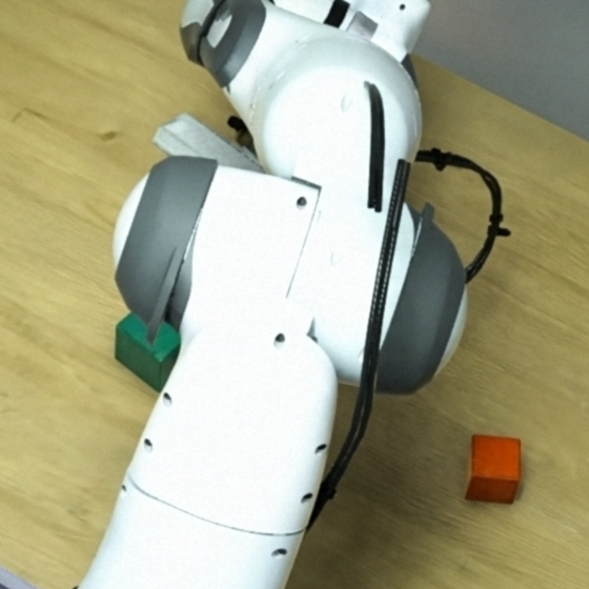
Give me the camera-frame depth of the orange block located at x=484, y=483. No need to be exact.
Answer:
approx. 2.0 m
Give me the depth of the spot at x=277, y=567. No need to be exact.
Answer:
approx. 1.4 m
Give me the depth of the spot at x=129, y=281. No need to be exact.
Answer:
approx. 1.5 m
